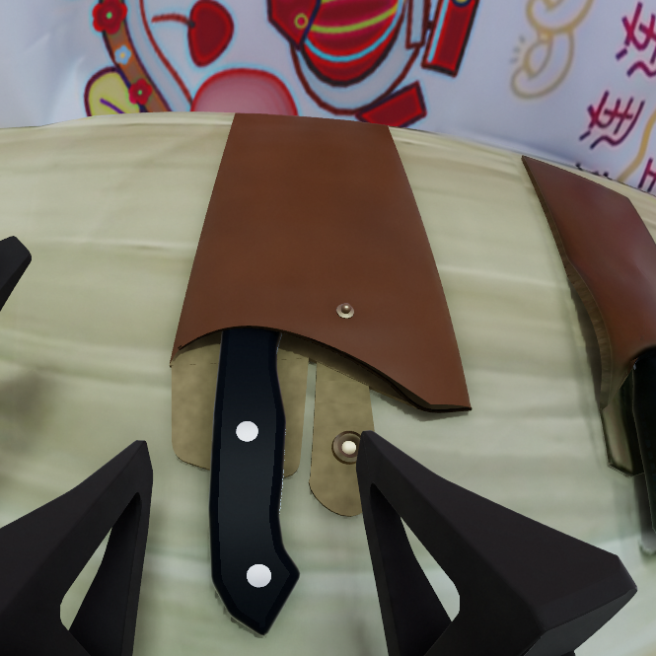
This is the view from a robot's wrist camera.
I'd like the distance from the camera to the point at 282,141. (Unit: cm) Answer in JSON.
=> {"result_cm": 25.3}
How far from the cleaver located at 240,460 is the point at 345,121 in cm? Answer in JSON.
=> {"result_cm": 25.4}
How far is the point at 345,121 from me, looking through this camera in cm? Answer in JSON.
=> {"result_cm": 28.7}
Compared with the brown leather blade guard located at 270,250, is the cleaver located at 240,460 farther from the camera? Answer in JSON.
=> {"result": false}
Tell me the distance from the viewpoint to the point at 201,266. (Unit: cm) Answer in JSON.
=> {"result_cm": 18.2}
camera to the point at 211,503 distance pls
(Unit: cm) Answer in JSON.
=> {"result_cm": 12.3}
Quick sanity check: the point at 318,125 more than 40 centimetres out from the camera? Answer in JSON.
=> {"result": false}
does the point at 331,228 exceed 9 centimetres in distance from the camera
Answer in JSON.
=> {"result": true}
